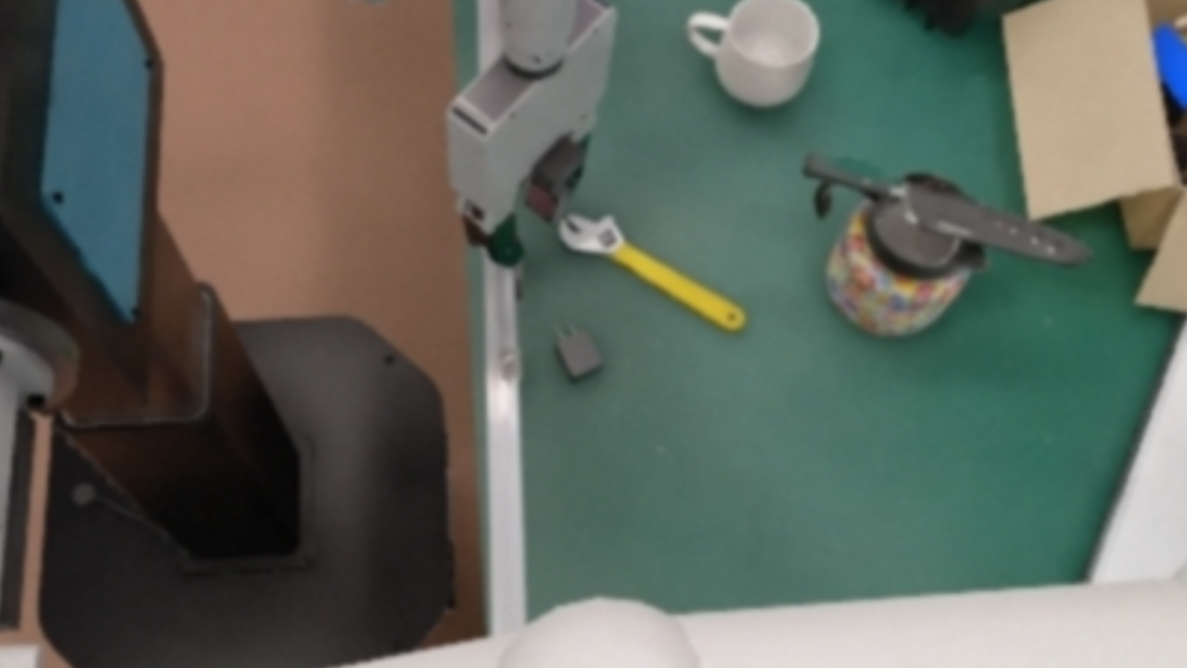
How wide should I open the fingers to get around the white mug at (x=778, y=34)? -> I'd put it at 10 cm.
